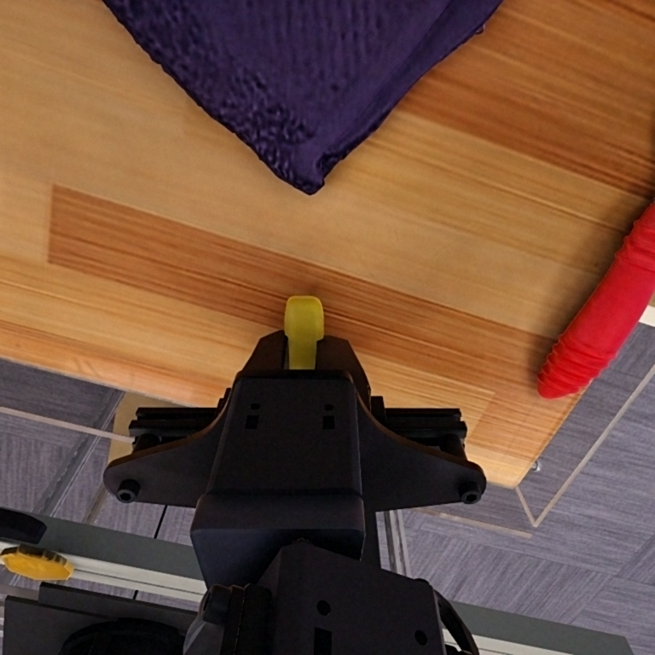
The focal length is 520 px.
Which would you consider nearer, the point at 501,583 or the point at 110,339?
the point at 110,339

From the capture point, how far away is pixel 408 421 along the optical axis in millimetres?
154

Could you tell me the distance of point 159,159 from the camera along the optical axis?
17.5cm

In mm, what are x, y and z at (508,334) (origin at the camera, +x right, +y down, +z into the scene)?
(73, 3, 208)

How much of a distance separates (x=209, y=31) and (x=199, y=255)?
7.4 centimetres

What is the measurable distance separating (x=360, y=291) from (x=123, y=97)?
104 mm

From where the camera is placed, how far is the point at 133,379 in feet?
0.717

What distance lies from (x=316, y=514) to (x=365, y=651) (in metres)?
0.022

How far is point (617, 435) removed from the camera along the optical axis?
3.303ft

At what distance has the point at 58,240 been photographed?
189 mm

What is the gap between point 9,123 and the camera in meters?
0.169

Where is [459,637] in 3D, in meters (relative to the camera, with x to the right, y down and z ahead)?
(0.031, 0.072, 0.120)

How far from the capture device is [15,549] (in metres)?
0.263

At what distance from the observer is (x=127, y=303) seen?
201 mm

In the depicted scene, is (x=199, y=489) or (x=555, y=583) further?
(x=555, y=583)

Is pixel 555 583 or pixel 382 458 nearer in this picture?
pixel 382 458

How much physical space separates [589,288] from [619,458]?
1007mm
